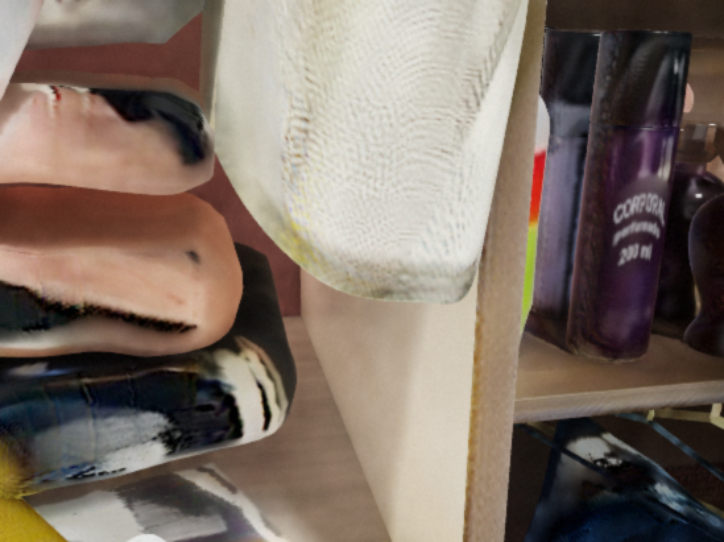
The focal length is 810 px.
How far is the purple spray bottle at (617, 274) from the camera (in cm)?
46.5
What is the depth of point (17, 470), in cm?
37.3
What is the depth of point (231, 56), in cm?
19.0
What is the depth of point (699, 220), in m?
0.479
